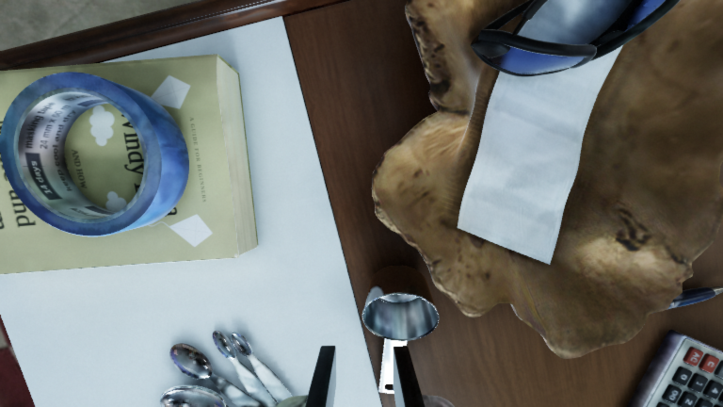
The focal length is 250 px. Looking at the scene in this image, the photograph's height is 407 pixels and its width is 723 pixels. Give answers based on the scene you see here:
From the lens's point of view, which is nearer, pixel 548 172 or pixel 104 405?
pixel 548 172

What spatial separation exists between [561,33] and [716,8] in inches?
3.58

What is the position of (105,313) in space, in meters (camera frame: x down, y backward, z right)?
(0.093, -0.216, -0.217)

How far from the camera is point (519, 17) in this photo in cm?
18.4

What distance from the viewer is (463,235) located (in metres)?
0.177

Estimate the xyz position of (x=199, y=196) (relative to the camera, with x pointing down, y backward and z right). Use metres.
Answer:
(-0.005, -0.174, -0.111)

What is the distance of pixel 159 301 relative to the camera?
0.708 ft

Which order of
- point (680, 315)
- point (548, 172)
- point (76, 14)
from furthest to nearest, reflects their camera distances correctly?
point (76, 14)
point (680, 315)
point (548, 172)

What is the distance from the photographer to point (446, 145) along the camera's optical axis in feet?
0.556

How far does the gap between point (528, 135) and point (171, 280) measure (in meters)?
0.306

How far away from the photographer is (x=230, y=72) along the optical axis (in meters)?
0.186

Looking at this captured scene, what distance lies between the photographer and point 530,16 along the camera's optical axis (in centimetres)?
14.8

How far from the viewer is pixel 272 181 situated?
8.18 inches

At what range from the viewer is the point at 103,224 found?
0.500 ft

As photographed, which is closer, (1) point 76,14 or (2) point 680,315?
(2) point 680,315

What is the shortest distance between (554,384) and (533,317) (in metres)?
0.114

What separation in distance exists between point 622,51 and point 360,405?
0.356m
